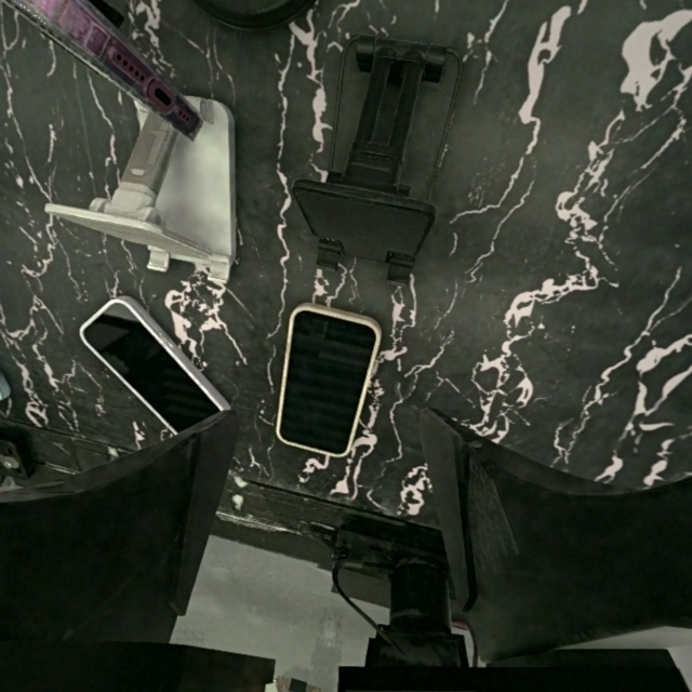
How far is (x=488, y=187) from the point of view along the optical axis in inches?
8.78

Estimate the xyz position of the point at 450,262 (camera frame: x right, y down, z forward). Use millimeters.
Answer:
(77, -62, 248)

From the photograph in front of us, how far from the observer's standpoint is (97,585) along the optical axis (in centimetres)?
7.0

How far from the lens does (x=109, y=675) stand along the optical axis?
0.02m

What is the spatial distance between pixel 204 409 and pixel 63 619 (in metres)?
0.29

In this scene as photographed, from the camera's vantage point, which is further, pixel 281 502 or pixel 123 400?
pixel 281 502

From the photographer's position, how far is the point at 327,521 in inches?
16.11

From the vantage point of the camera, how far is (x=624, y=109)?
0.20 metres

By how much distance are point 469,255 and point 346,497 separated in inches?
11.28

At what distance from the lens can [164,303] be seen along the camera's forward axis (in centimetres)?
30.5

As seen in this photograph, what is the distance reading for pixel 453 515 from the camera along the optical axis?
0.349 feet

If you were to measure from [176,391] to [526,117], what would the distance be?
357 millimetres

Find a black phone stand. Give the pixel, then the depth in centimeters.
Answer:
(402, 131), 16.9 centimeters

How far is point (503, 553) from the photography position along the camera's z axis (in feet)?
0.26

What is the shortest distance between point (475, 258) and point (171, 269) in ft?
0.81

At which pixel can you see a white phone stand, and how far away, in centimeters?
(169, 175), 24.4 centimeters

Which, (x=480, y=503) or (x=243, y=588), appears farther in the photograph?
(x=243, y=588)

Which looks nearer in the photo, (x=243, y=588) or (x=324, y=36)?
(x=324, y=36)

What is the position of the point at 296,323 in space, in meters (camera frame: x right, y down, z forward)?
(-0.041, -0.018, 0.279)
